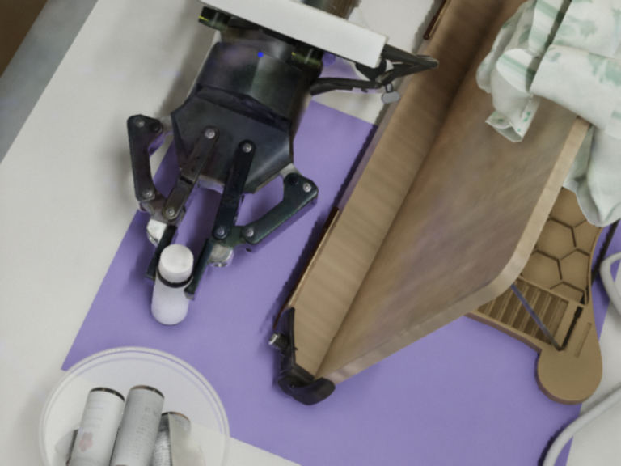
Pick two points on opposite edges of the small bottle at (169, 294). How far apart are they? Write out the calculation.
Actual size: about 2.2 cm
Edge pixels: (153, 292), (185, 296)
Size in pixels = sqrt((185 - 153)^2 + (296 - 292)^2) = 32 px
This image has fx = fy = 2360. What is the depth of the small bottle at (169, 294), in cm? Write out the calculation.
Depth = focal length * actual size / size in pixels = 2360 * 2.2 / 32 = 162.2 cm
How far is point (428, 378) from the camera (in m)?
1.56
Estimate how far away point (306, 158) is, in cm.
163.1
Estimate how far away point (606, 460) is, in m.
1.55
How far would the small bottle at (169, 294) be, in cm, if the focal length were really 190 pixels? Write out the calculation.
Depth = focal length * actual size / size in pixels = 190 * 2.2 / 32 = 13.1 cm
